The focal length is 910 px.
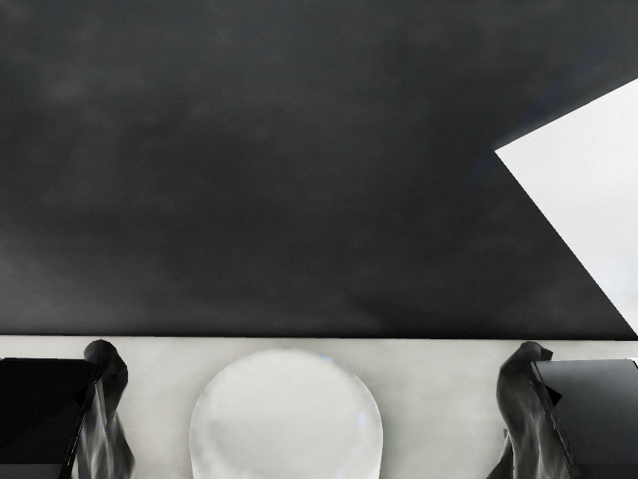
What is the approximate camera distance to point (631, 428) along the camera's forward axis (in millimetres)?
76

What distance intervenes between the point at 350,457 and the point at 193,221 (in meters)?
0.032

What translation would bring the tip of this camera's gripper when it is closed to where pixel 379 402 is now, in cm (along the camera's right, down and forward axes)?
(0.8, 0.2, 1.8)

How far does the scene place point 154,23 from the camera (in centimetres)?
8.2

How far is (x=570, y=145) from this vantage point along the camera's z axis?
9.3 cm

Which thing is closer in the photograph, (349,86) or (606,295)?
(349,86)

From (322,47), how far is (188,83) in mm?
13

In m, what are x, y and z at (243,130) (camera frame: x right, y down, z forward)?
(-0.007, -0.011, 0.091)

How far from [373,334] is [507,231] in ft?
0.076

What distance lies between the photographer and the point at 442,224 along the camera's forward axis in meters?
0.101

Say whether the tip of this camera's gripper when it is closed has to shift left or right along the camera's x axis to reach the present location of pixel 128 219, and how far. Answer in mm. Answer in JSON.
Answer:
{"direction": "left", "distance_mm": 20}

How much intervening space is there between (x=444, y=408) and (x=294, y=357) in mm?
26

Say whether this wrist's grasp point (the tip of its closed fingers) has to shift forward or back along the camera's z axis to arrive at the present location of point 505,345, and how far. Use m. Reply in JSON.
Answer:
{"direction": "forward", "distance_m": 0.024}

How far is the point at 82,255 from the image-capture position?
0.104 meters

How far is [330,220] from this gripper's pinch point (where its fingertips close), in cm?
2.2

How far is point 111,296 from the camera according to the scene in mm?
109

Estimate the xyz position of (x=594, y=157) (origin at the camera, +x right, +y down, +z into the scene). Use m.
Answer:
(0.028, -0.008, 0.094)

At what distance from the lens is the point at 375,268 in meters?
0.106

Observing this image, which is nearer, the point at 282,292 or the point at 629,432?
the point at 629,432

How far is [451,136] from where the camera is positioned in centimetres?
9.2

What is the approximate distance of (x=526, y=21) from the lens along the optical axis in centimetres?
8.3

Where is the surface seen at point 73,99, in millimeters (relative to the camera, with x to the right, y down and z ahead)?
(-24, -14, 88)

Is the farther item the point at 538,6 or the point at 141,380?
the point at 141,380

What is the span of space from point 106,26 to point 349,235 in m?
0.036
